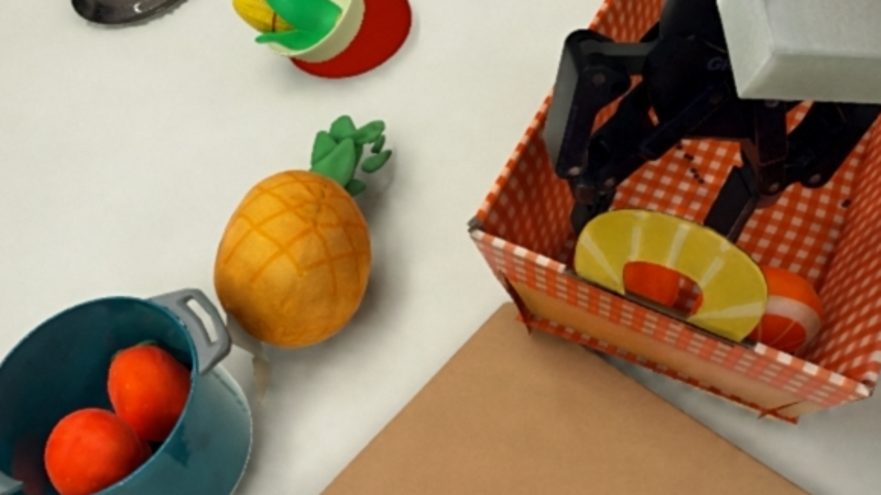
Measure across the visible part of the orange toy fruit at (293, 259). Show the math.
Actual span ≈ 8.2 cm
Opposite edges: (219, 246), (368, 273)
Apparent span = √((368 - 219)² + (273 - 246)²) = 151 px
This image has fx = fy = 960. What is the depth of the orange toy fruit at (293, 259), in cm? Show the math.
Distance from the camera = focal length · actual span / apparent span = 960 · 8.2 / 151 = 52.1 cm
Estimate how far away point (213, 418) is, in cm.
47.0
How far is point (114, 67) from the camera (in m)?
0.74
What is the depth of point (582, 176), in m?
0.42
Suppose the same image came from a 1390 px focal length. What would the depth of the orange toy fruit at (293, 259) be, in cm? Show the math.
Distance from the camera = focal length · actual span / apparent span = 1390 · 8.2 / 151 = 75.5 cm
